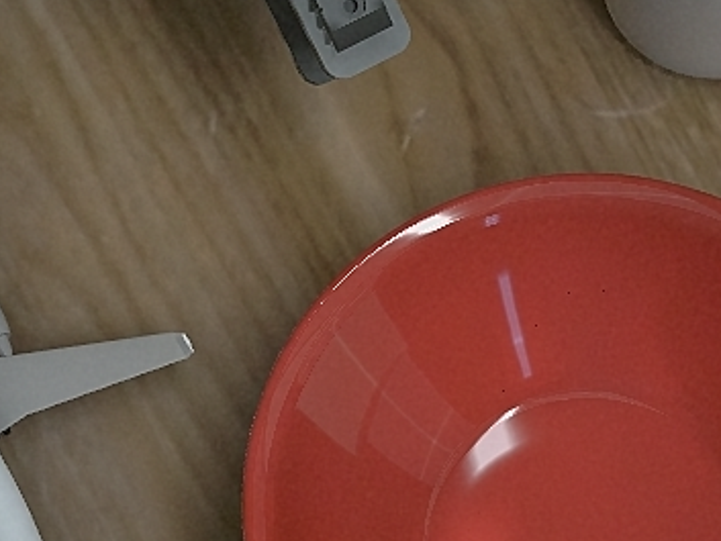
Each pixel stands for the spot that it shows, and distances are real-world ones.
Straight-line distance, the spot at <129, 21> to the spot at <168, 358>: 103 mm.
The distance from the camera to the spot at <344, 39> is 763 mm.
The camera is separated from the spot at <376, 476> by 823 mm.
